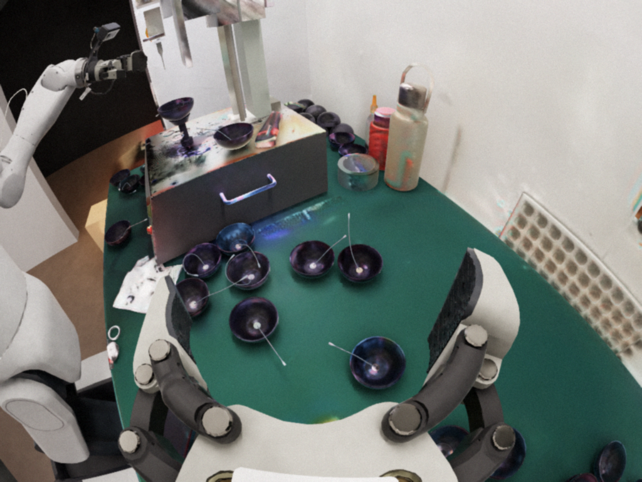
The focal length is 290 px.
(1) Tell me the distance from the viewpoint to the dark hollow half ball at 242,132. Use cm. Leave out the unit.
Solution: 53.4
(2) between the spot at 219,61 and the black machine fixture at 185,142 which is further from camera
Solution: spot at 219,61
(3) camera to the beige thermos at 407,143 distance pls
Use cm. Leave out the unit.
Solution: 56.9
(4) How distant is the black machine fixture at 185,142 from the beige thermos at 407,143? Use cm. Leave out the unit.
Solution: 46.9
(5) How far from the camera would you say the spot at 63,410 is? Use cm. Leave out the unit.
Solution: 32.0
